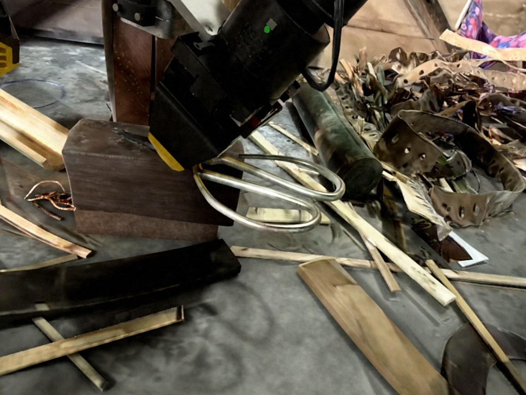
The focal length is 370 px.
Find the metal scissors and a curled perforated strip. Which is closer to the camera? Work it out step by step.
Metal scissors: pixel (300, 190), depth: about 27.8 cm
Curled perforated strip: pixel (403, 140), depth: about 51.0 cm
Compare the depths: 27.8 < 51.0
Closer: metal scissors
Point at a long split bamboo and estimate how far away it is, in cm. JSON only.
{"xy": [4, 111], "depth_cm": 47.3}
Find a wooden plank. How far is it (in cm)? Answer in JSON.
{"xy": [335, 286], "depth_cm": 37.3}
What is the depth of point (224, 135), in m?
0.244
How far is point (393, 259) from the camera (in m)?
0.422
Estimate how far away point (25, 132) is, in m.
0.465
